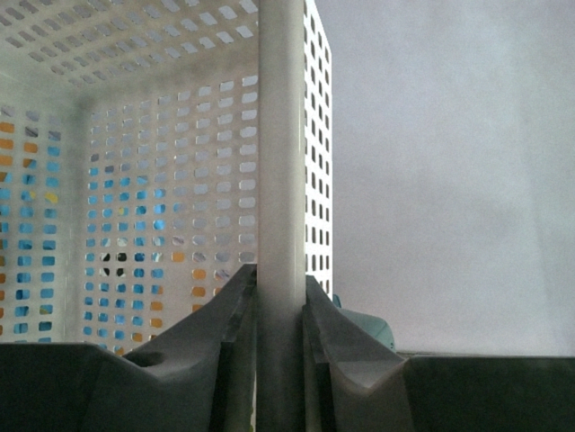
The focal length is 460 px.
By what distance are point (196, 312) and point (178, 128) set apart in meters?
0.372

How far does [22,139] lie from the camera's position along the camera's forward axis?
0.970 ft

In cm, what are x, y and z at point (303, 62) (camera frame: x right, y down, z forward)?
(0.4, -4.0, 12.0)

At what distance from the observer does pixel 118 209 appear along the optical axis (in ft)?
0.961

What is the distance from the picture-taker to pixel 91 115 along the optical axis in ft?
1.038

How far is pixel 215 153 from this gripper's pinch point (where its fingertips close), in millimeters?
131

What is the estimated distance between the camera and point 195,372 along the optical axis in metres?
0.063

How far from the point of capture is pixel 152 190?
0.913 feet

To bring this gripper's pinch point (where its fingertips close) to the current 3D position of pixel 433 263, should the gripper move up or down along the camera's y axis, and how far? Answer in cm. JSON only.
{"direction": "down", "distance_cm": 4.6}

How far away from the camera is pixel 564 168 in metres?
0.395

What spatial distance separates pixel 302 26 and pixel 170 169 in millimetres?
170

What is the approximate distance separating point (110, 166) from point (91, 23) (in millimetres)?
308

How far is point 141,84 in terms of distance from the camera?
290 mm

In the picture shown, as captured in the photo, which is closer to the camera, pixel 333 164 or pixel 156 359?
pixel 156 359

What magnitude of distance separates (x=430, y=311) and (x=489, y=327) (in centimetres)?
10.4

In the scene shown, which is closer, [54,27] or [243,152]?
[54,27]

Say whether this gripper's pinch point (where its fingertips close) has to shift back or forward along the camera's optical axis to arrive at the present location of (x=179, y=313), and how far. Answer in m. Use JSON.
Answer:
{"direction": "forward", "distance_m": 0.118}

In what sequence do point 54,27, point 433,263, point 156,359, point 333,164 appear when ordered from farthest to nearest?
point 433,263 > point 333,164 > point 54,27 > point 156,359

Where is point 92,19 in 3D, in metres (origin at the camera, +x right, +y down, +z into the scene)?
(-0.102, -0.103, 0.242)

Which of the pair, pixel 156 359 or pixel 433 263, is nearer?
pixel 156 359

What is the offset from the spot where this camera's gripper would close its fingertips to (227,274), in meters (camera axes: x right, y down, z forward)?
(-0.092, 0.078, 0.592)

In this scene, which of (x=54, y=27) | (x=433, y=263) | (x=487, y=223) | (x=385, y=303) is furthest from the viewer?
(x=385, y=303)

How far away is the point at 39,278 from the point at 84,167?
78 mm

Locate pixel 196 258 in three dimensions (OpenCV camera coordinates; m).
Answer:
(-0.130, 0.061, 0.662)

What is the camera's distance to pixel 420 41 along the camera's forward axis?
0.311 meters

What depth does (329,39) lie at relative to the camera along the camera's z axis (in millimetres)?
322

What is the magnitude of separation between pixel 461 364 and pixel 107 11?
254 millimetres
